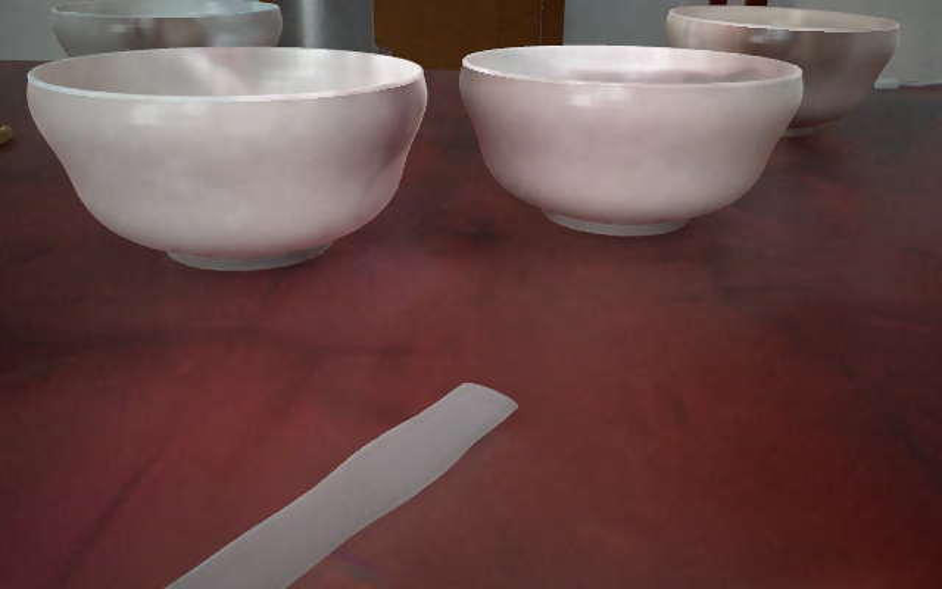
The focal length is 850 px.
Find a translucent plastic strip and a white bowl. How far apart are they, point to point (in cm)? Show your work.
Translucent plastic strip: pixel (348, 488), depth ≈ 15.4 cm
White bowl: pixel (184, 146), depth ≈ 21.9 cm
Gap across the image ≈ 9.0 cm
Depth gap = 21.9 - 15.4 = 6.5 cm
Straight-line distance = sqrt(gap across the image^2 + depth gap^2) = sqrt(9.0^2 + 6.5^2) = 11.1 cm
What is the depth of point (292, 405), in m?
0.194
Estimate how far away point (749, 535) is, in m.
0.154
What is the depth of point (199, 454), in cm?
17.5
